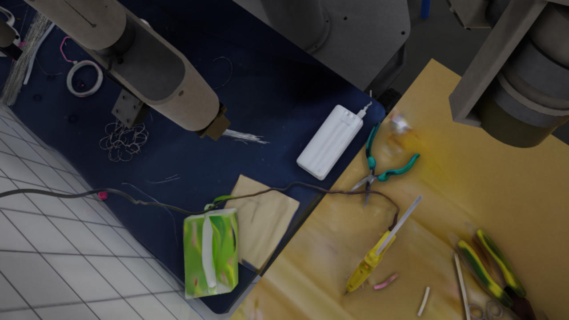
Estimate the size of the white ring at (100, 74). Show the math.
Actual span ≈ 9.1 cm
Opposite edges: (70, 92), (97, 65)
Apparent span = √((97 - 70)² + (92 - 65)²) = 38 px
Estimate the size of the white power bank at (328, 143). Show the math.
Actual span ≈ 15.1 cm
Opposite edges: (308, 171), (351, 112)
Apparent span = √((351 - 308)² + (171 - 112)²) = 73 px
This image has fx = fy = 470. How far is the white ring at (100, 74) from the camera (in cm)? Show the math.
Depth = focal length · actual span / apparent span = 470 · 9.1 / 38 = 112.6 cm
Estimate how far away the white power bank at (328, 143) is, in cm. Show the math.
Depth = focal length · actual span / apparent span = 470 · 15.1 / 73 = 97.2 cm
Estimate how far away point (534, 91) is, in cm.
33.5
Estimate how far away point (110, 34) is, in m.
0.345
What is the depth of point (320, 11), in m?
1.356
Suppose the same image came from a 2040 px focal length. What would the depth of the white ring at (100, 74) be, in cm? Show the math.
Depth = focal length · actual span / apparent span = 2040 · 9.1 / 38 = 488.5 cm
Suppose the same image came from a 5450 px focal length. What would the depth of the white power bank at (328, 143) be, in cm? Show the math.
Depth = focal length · actual span / apparent span = 5450 · 15.1 / 73 = 1127.3 cm
